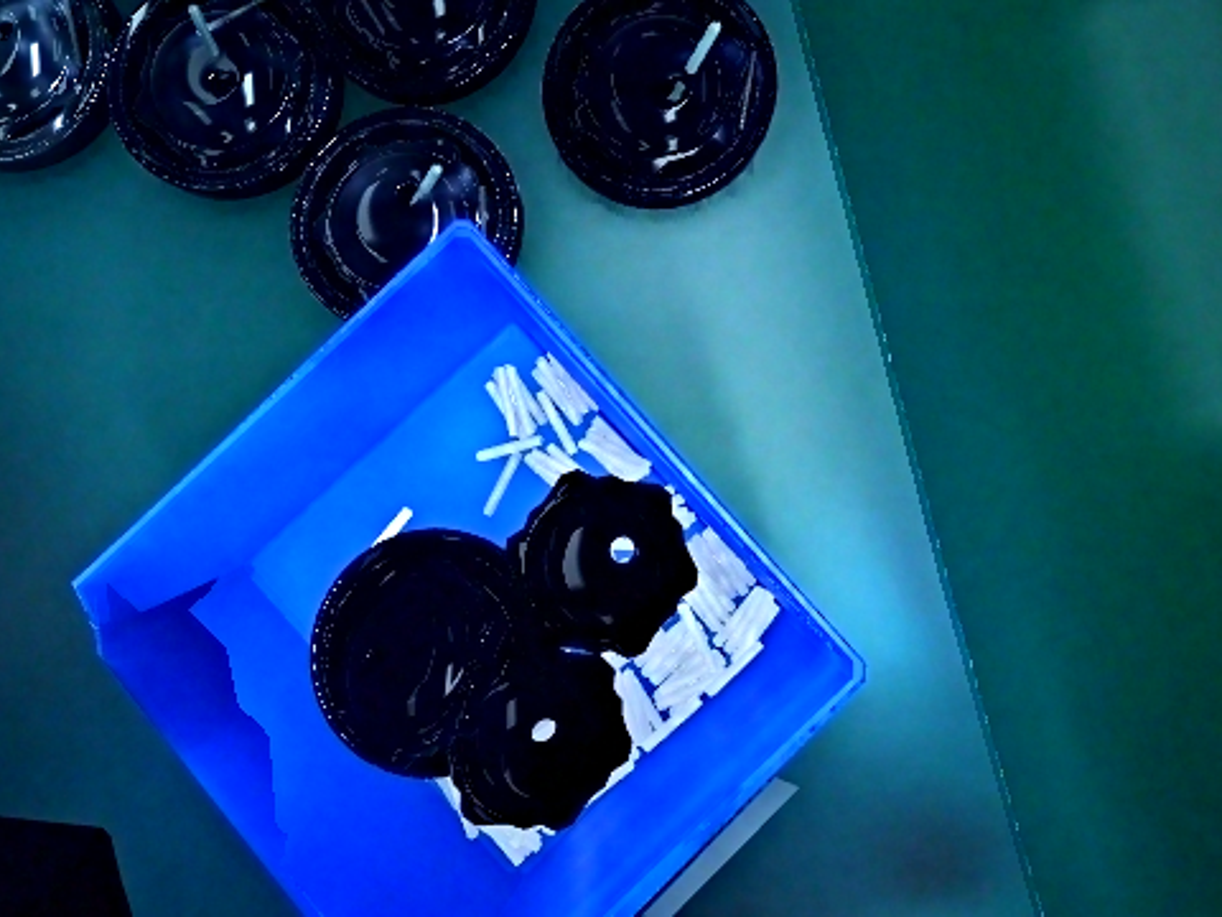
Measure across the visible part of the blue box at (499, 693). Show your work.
Actual span ≈ 12.7 cm
Edges: (250, 415), (685, 901)
Apparent span = √((685 - 250)² + (901 - 415)²) = 652 px
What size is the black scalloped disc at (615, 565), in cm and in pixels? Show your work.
Actual span ≈ 4.9 cm
Edges: (504, 548), (697, 579)
Apparent span = √((697 - 504)² + (579 - 548)²) = 195 px
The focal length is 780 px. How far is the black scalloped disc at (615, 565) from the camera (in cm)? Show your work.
Distance = focal length × actual span / apparent span = 780 × 4.9 / 195 = 19.6 cm
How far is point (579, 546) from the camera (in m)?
0.188
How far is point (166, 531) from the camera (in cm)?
15.9
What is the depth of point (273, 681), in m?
0.200
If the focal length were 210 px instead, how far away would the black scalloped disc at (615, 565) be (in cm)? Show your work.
Distance = focal length × actual span / apparent span = 210 × 4.9 / 195 = 5.3 cm
